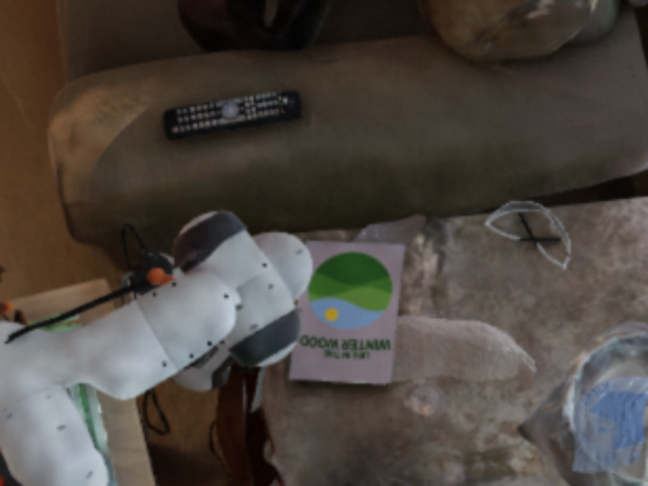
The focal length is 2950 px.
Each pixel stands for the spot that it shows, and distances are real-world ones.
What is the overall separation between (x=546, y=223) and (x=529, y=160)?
0.424 feet

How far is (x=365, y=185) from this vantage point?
4439 millimetres

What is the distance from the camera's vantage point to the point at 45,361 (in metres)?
3.83

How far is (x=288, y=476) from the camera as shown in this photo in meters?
4.38

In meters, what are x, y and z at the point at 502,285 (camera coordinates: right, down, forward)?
(0.271, 0.065, 4.481)

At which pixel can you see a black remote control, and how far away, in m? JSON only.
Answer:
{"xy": [175, 120], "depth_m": 4.413}

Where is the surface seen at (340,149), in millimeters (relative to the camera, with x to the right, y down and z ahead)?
(25, -140, 4422)

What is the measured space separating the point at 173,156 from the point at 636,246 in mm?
721

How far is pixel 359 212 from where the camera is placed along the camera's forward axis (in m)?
4.48

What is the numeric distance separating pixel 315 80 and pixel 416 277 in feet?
1.11

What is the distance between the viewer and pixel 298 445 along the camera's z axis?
4.40 meters

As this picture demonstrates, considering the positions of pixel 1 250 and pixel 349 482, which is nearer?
pixel 349 482

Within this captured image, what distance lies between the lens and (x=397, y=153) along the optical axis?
14.514 feet

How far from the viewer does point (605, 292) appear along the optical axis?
14.671ft

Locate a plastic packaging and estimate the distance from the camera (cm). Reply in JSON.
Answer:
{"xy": [600, 426], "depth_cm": 409.5}

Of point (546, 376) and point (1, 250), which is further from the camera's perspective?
point (1, 250)

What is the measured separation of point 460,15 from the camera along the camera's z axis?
4402 mm

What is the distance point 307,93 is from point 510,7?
345mm
